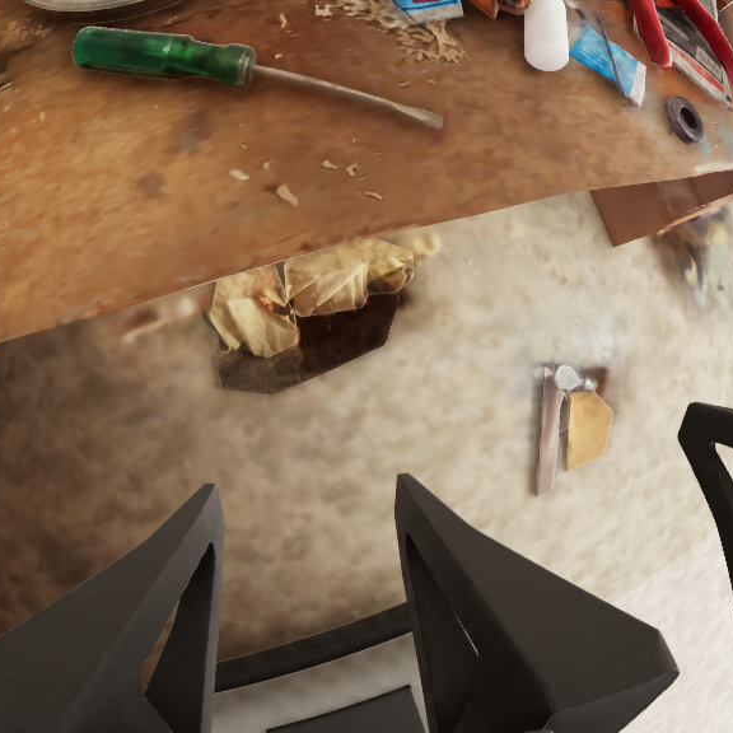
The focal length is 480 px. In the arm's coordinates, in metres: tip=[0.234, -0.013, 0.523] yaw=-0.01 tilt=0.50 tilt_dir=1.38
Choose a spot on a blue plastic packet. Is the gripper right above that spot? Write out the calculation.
Blue plastic packet: at (628, 66)
Where the gripper would land: (270, 394)
Offset right in the image ~ 0.239 m
Offset up in the image ~ 0.226 m
Image right, in the arm's axes = (cos(yaw), sin(yaw)) = (cos(-0.01), sin(-0.01)) = (1.000, -0.010)
Image up, in the arm's axes = (-sin(yaw), cos(yaw)) = (0.010, 1.000)
Move = offset right * image right + offset up * image up = 0.239 * (1.000, -0.010) + 0.226 * (0.010, 1.000) = (0.241, 0.224) m
New position = tip + move = (0.234, -0.013) + (0.241, 0.224) = (0.475, 0.211) m
Length of the move = sqrt(0.241**2 + 0.224**2) = 0.329 m
Lined up (within 0.02 m)? 0.329 >= 0.02, so no
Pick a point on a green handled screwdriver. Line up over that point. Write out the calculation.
Green handled screwdriver: at (236, 60)
Where the gripper would land: (270, 394)
Offset right in the image ~ -0.018 m
Offset up in the image ~ 0.181 m
Image right, in the arm's axes = (cos(yaw), sin(yaw)) = (cos(-0.01), sin(-0.01)) = (1.000, -0.010)
Image up, in the arm's axes = (-sin(yaw), cos(yaw)) = (0.010, 1.000)
Move = offset right * image right + offset up * image up = -0.018 * (1.000, -0.010) + 0.181 * (0.010, 1.000) = (-0.016, 0.181) m
New position = tip + move = (0.234, -0.013) + (-0.016, 0.181) = (0.218, 0.168) m
Length of the move = sqrt((-0.016)**2 + 0.181**2) = 0.182 m
Lined up before the move (within 0.02 m)? 0.182 >= 0.02, so no
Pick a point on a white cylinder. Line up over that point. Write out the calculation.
White cylinder: at (547, 27)
Where the gripper would land: (270, 394)
Offset right in the image ~ 0.160 m
Offset up in the image ~ 0.225 m
Image right, in the arm's axes = (cos(yaw), sin(yaw)) = (cos(-0.01), sin(-0.01)) = (1.000, -0.010)
Image up, in the arm's axes = (-sin(yaw), cos(yaw)) = (0.010, 1.000)
Move = offset right * image right + offset up * image up = 0.160 * (1.000, -0.010) + 0.225 * (0.010, 1.000) = (0.162, 0.223) m
New position = tip + move = (0.234, -0.013) + (0.162, 0.223) = (0.396, 0.210) m
Length of the move = sqrt(0.162**2 + 0.223**2) = 0.276 m
Lined up before the move (within 0.02 m)? 0.276 >= 0.02, so no
